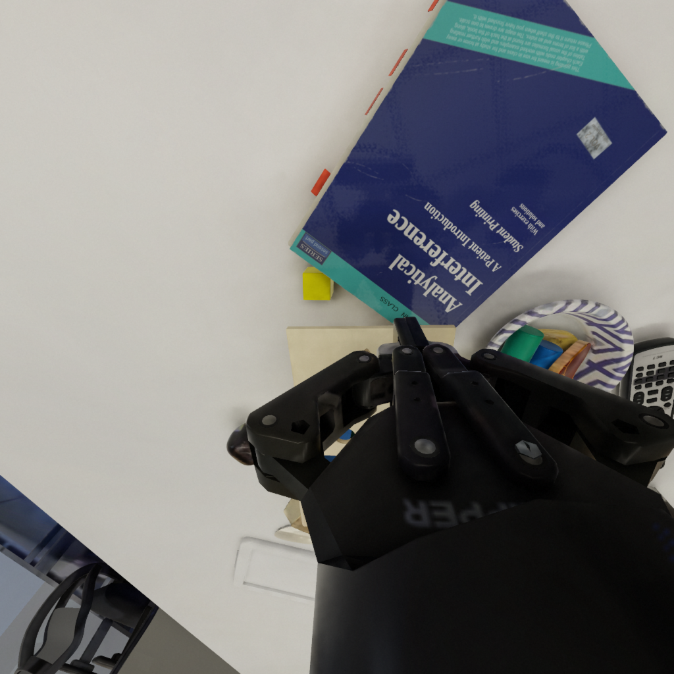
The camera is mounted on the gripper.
How much farther the white plastic lid at [260, 559] is than pixel [543, 224] from the camera: fifteen inches.
The distance from the camera to the book at [465, 211] is ten inches.
Of pixel [539, 95] and pixel [552, 582], the one in front from the camera's view is pixel [552, 582].
Between pixel [160, 235] and pixel [116, 434], the one that lies farther from the camera is pixel [116, 434].
The estimated depth of pixel [555, 257] from the camera is twelve inches.
The actual distance between the white plastic lid at [260, 559] and the book at [465, 211] is close to twenty-nine inches.
